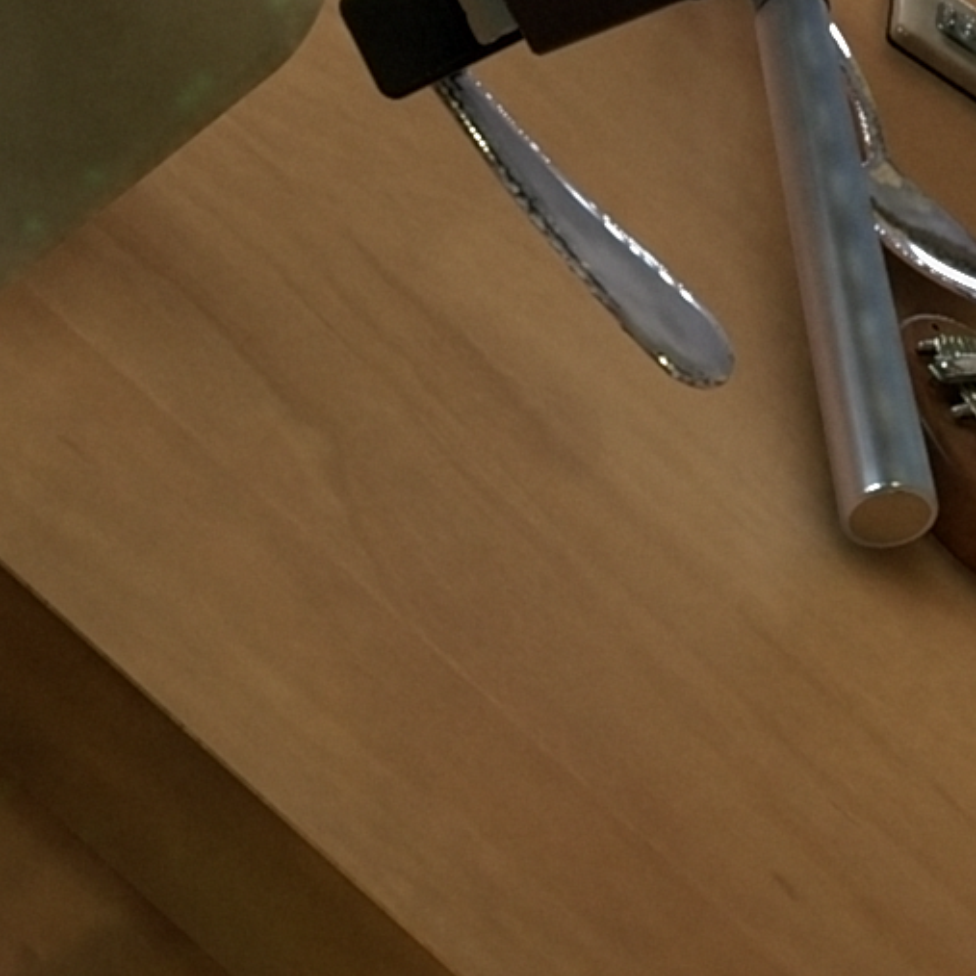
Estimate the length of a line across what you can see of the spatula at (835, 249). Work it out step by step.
True size ≈ 1.9 cm
Edges: (795, 257), (879, 242)
Size in the image = √((879 - 795)² + (257 - 242)²) = 85 px
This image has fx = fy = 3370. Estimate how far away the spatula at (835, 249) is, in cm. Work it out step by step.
Depth = focal length · true size / size in the image = 3370 · 1.9 / 85 = 75.3 cm
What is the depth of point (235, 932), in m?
0.58
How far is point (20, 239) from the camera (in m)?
0.47
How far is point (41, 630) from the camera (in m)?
0.57
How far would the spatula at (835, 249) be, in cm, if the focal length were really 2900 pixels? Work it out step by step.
Depth = focal length · true size / size in the image = 2900 · 1.9 / 85 = 64.8 cm
